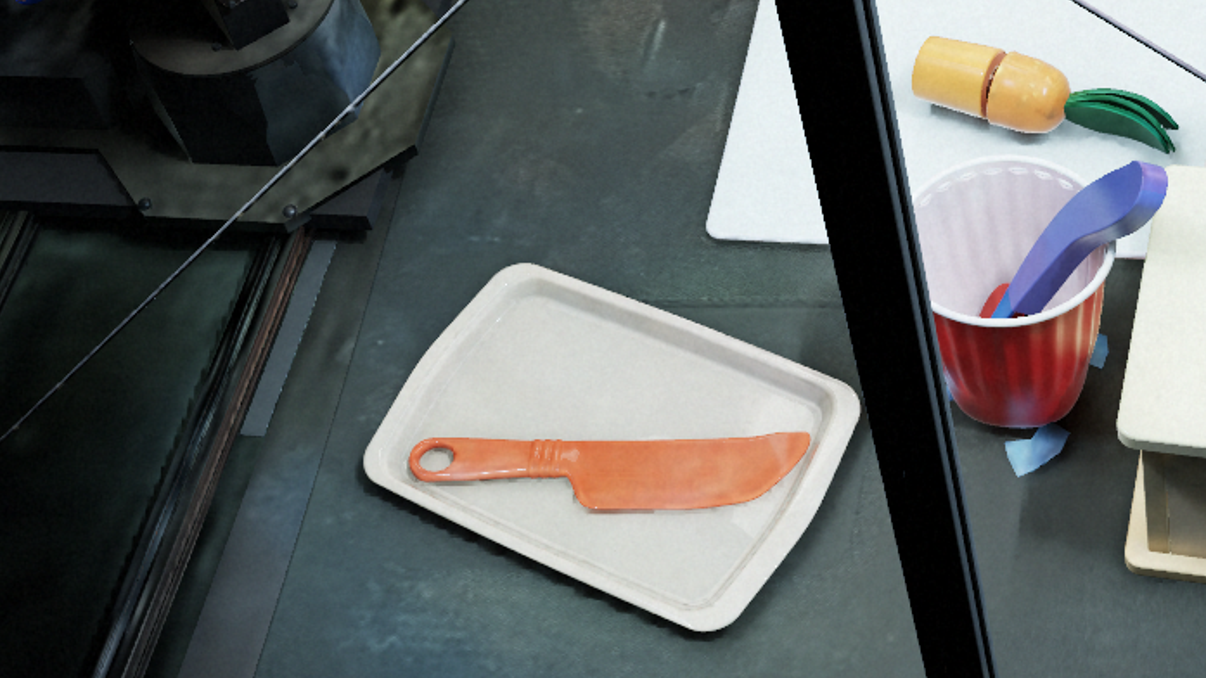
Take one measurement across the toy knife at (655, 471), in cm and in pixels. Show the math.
Physical span ~ 18.8 cm
Edges: (415, 476), (792, 469)
Apparent span = sqrt((792 - 415)**2 + (476 - 469)**2) = 377 px
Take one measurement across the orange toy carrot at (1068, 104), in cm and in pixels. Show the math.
Physical span ~ 8.9 cm
Edges: (991, 84), (1164, 130)
Apparent span = sqrt((1164 - 991)**2 + (130 - 84)**2) = 179 px
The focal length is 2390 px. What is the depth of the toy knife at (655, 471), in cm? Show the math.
Depth = focal length * physical span / apparent span = 2390 * 18.8 / 377 = 119.2 cm
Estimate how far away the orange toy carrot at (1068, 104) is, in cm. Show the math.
Depth = focal length * physical span / apparent span = 2390 * 8.9 / 179 = 118.8 cm
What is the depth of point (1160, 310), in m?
1.037
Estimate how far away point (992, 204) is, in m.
1.131
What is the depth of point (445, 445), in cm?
120.2
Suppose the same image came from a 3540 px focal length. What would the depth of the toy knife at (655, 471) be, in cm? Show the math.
Depth = focal length * physical span / apparent span = 3540 * 18.8 / 377 = 176.5 cm
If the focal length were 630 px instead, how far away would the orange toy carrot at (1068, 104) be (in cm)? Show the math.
Depth = focal length * physical span / apparent span = 630 * 8.9 / 179 = 31.3 cm
